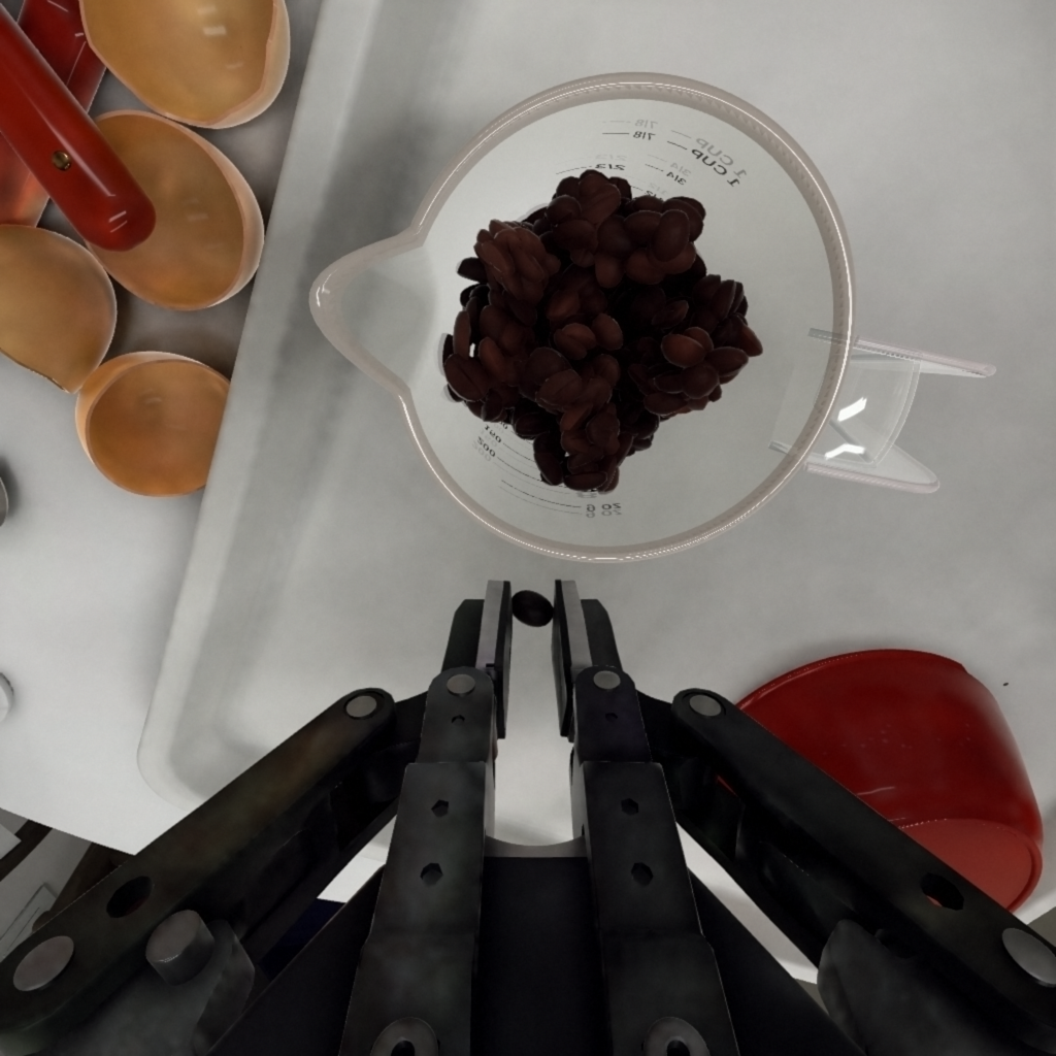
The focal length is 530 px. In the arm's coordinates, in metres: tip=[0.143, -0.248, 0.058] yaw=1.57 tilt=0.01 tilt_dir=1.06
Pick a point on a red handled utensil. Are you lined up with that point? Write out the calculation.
Red handled utensil: pixel (98, 182)
Where the gripper would land: (529, 514)
Gap right in the image ≈ -0.096 m
Gap up in the image ≈ 0.102 m
Image right, in the arm's axes = (cos(yaw), sin(yaw)) = (cos(1.57), sin(1.57)) = (0.001, 1.000)
Image up, in the arm's axes = (-sin(yaw), cos(yaw)) = (-1.000, 0.001)
Move = gap right × image right + gap up × image up = -0.096 × (0.001, 1.000) + 0.102 × (-1.000, 0.001) = (-0.102, -0.096) m
New position = tip + move = (0.143, -0.248) + (-0.102, -0.096) = (0.041, -0.344) m
Distance to move = √((-0.102)² + (-0.096)²) = 0.140 m
Lined up (within 0.02 m)? 0.140 ≥ 0.02, so no
